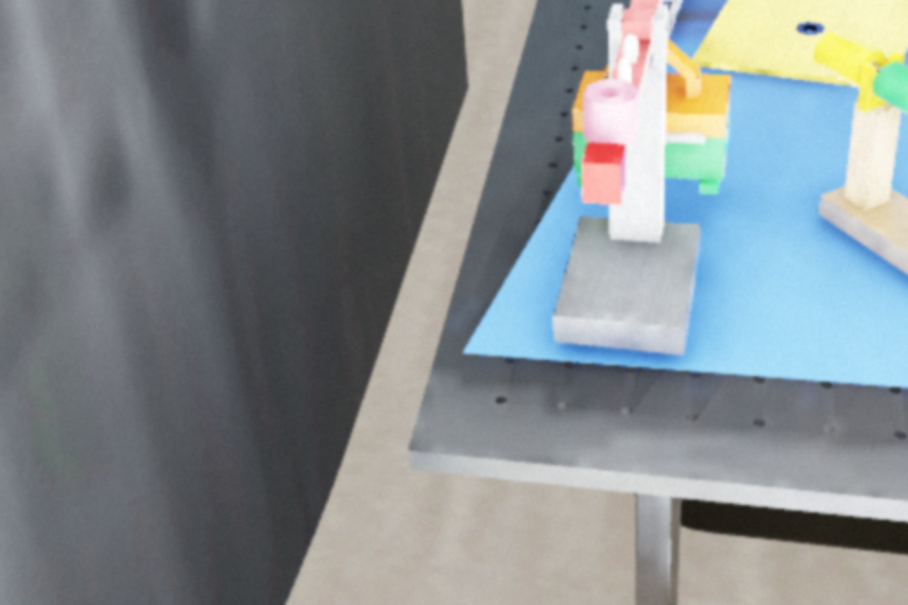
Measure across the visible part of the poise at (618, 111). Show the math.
Real size ≈ 2.3 cm
Opposite edges: (583, 111), (638, 111)
Apparent size = 638 - 583 = 55 px
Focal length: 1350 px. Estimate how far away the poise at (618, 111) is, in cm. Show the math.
Distance = focal length × real size / apparent size = 1350 × 2.3 / 55 = 56.5 cm
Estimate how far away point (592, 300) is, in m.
0.68
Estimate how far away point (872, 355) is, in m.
0.65
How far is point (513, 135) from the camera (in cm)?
85.7
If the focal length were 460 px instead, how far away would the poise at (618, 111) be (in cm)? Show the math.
Distance = focal length × real size / apparent size = 460 × 2.3 / 55 = 19.2 cm
